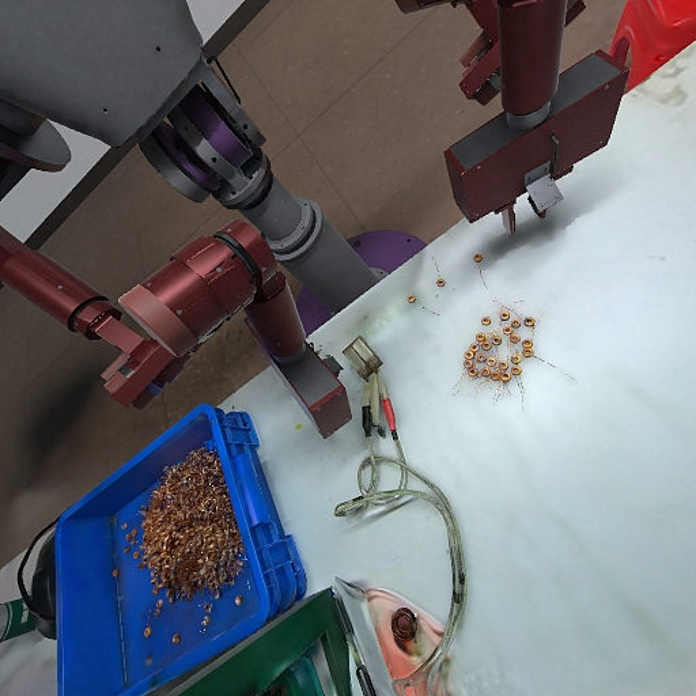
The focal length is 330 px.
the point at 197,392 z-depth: 176.9cm
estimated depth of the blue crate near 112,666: 56.9cm
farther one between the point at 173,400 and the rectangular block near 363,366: the point at 173,400
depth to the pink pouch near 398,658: 40.2cm
